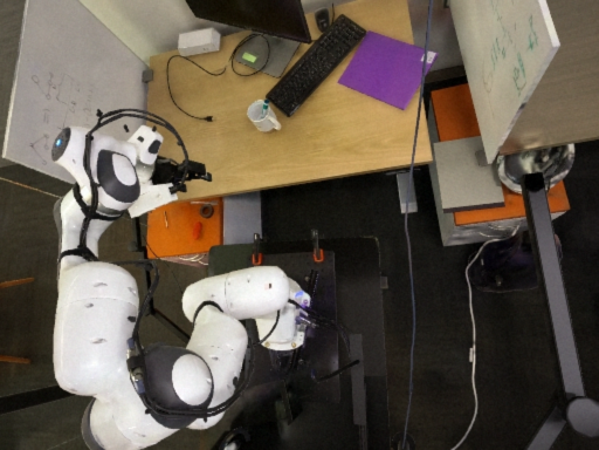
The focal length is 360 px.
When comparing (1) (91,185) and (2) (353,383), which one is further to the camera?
(2) (353,383)

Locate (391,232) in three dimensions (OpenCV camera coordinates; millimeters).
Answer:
(504, 42, 1998)

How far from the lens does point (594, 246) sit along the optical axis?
172.2 cm

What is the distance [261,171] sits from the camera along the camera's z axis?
1.417 metres

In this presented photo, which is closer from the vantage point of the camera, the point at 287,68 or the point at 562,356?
the point at 562,356

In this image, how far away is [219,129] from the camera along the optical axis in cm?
151.5

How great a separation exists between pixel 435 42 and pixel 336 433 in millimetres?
1789

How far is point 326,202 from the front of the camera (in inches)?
84.19

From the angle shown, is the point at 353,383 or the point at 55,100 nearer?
the point at 353,383

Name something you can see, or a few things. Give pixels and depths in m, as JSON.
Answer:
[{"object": "white box", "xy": [208, 43], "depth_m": 1.560}, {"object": "black keyboard", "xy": [348, 36], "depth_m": 1.419}, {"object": "purple sheet", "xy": [385, 72], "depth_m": 1.355}]

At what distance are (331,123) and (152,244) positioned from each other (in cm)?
102.2

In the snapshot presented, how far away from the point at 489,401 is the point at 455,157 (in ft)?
3.791

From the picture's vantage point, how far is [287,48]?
1499mm

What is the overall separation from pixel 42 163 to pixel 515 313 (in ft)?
6.711

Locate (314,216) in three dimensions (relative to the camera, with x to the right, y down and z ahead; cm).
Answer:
(8.6, -5.2, 214.1)

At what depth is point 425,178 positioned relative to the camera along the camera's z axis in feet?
6.596

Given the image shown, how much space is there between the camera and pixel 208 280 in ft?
2.701

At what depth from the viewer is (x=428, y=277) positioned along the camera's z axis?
6.218 feet
